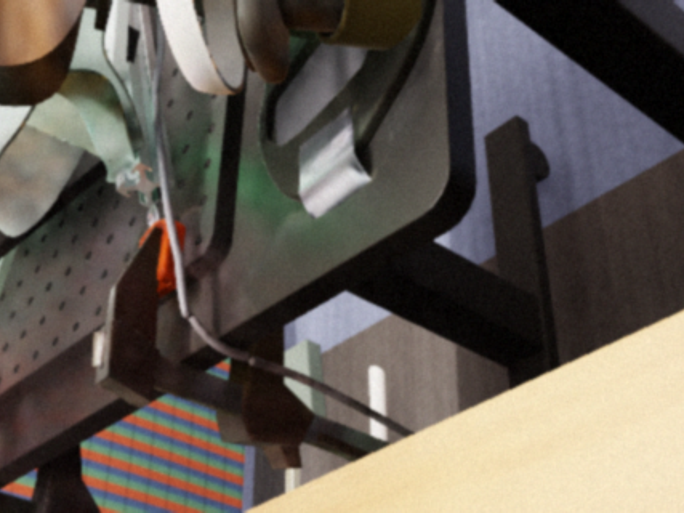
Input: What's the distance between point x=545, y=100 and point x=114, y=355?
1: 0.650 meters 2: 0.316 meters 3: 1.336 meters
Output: 3: 1.336 meters
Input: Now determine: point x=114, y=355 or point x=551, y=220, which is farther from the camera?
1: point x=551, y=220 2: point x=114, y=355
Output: 1: point x=551, y=220
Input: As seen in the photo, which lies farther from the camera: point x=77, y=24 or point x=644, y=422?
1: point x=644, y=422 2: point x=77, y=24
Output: 2: point x=77, y=24
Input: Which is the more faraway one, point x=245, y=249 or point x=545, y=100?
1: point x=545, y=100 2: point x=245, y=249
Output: 1: point x=545, y=100
